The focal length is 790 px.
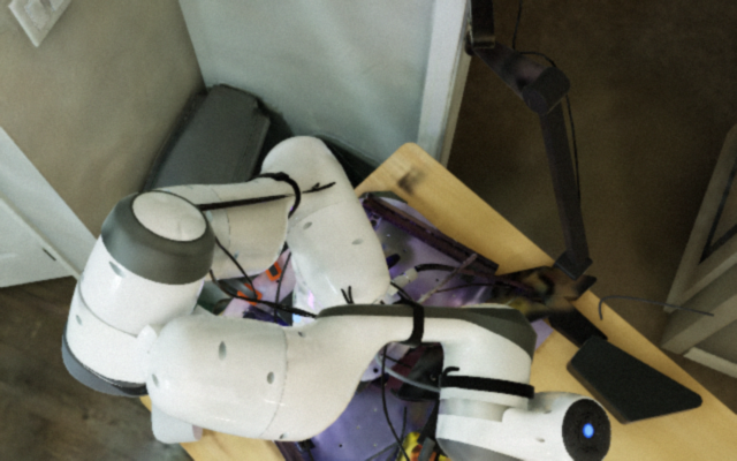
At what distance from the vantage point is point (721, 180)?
251.6 centimetres

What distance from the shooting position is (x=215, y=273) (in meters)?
0.876

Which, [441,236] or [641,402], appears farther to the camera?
[441,236]

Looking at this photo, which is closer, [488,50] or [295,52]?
[488,50]

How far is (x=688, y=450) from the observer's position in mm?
1312

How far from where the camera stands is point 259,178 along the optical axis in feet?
3.181

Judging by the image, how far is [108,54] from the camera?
1642 millimetres

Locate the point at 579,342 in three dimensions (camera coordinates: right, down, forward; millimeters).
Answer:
(362, 192, 1354)

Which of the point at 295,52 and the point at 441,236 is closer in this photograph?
the point at 441,236

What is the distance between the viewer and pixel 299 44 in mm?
1799

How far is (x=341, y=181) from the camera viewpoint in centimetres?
102.3

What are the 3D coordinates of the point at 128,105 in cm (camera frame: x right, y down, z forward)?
(-54.7, -28.5, 180.0)

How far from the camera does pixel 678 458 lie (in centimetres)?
130.7

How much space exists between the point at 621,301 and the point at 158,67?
1577 mm

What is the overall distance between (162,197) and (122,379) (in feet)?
0.593

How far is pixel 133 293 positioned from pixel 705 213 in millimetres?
2231

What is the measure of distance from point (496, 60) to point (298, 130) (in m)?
1.034
